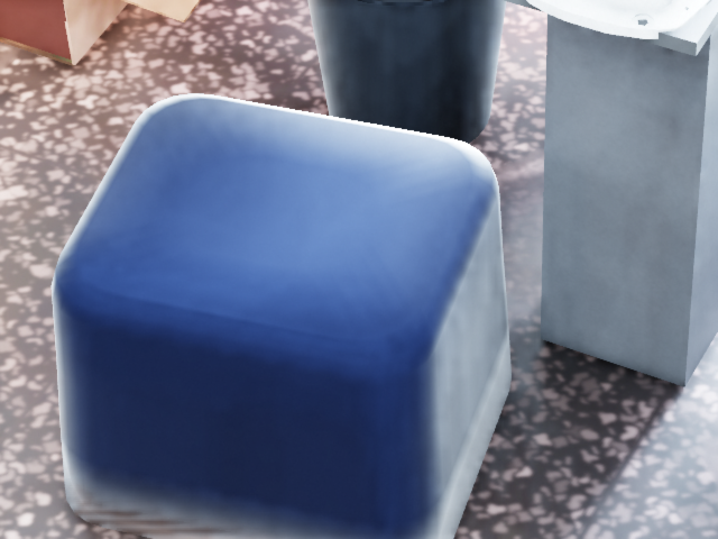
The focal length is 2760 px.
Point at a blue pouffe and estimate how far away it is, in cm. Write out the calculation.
Location: (344, 265)
Edge pixels: (53, 316), (508, 316)
Apparent span = 508 - 53 = 455 px
Physical span ~ 39.5 cm
Depth = focal length * physical span / apparent span = 2760 * 39.5 / 455 = 239.6 cm
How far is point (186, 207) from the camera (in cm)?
224.0
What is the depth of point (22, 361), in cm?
248.4
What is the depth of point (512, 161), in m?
2.66
